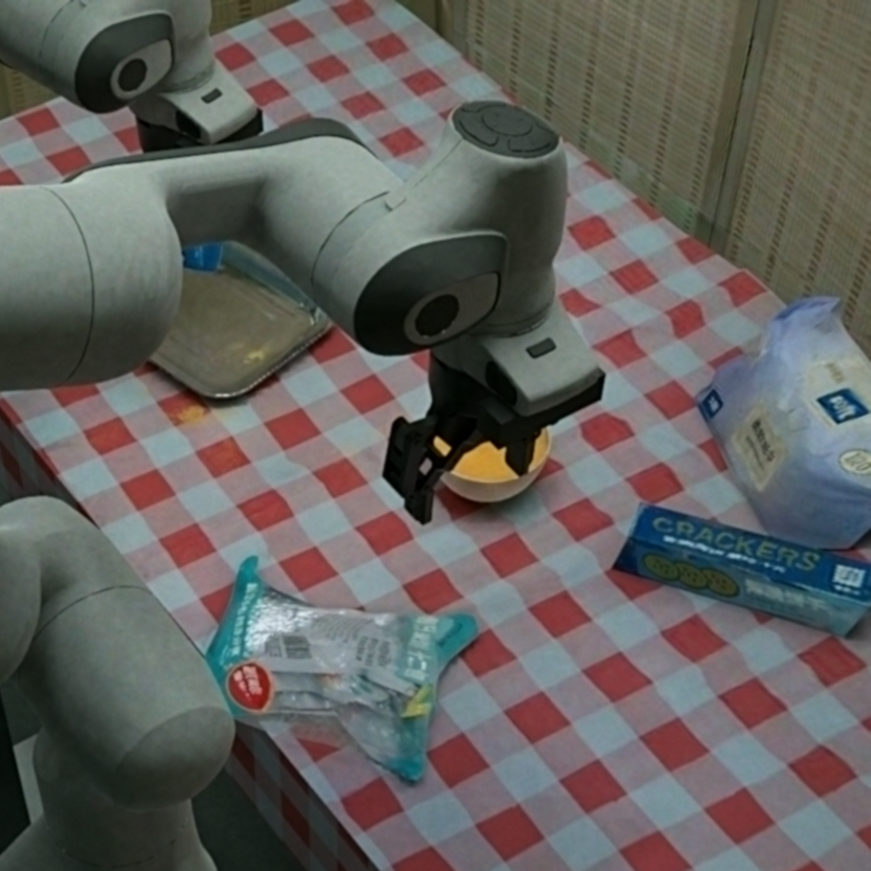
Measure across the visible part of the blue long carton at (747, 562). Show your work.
Real size ≈ 7.0 cm
Edge pixels: (735, 605), (756, 532)
Size in the image = √((756 - 735)² + (605 - 532)²) = 76 px
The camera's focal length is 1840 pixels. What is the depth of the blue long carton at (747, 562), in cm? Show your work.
Distance from the camera = focal length · real size / size in the image = 1840 · 7.0 / 76 = 169.5 cm
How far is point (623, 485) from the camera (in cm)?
179.5
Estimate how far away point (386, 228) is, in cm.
112.6
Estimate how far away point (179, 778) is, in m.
1.164
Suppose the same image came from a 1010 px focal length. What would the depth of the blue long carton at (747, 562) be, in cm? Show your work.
Distance from the camera = focal length · real size / size in the image = 1010 · 7.0 / 76 = 93.0 cm
